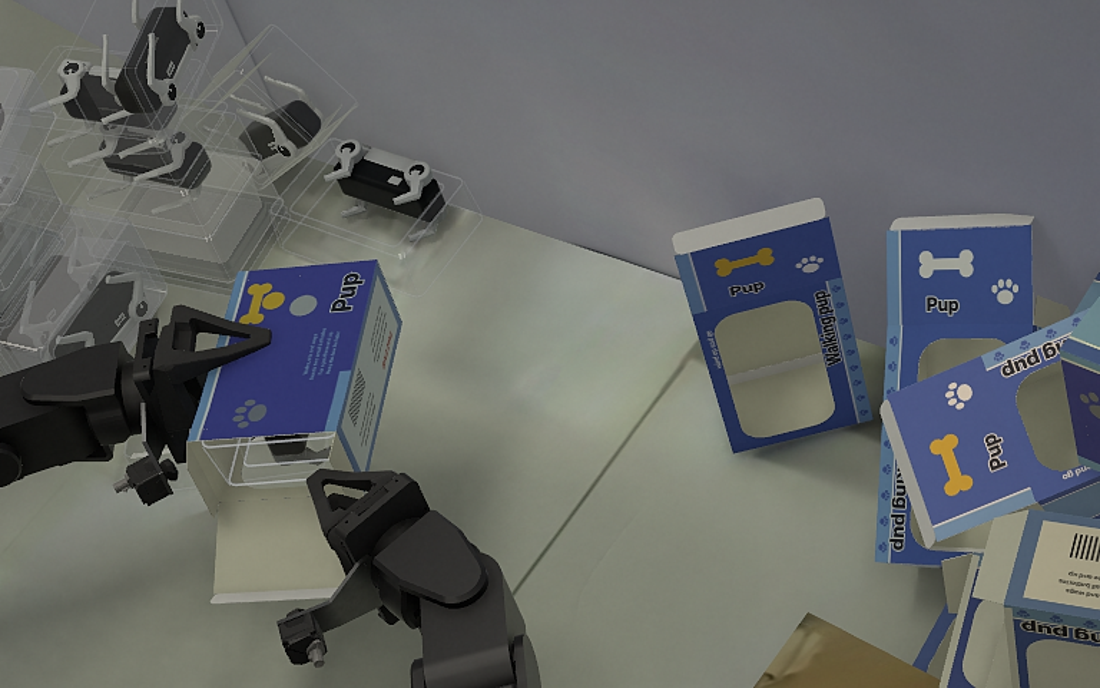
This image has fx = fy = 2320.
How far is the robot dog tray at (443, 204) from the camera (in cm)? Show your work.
Actual span ≈ 17.3 cm
Opposite edges: (289, 184), (463, 246)
Apparent span = √((463 − 289)² + (246 − 184)²) = 185 px
Distance from the camera = focal length × actual span / apparent span = 2320 × 17.3 / 185 = 217.0 cm
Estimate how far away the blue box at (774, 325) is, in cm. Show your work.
Actual span ≈ 11.5 cm
Opposite edges: (700, 344), (849, 307)
Apparent span = √((849 − 700)² + (344 − 307)²) = 154 px
Distance from the camera = focal length × actual span / apparent span = 2320 × 11.5 / 154 = 173.2 cm
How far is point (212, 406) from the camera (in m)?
1.711
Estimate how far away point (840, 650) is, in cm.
156.0
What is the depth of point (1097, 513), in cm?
155.7
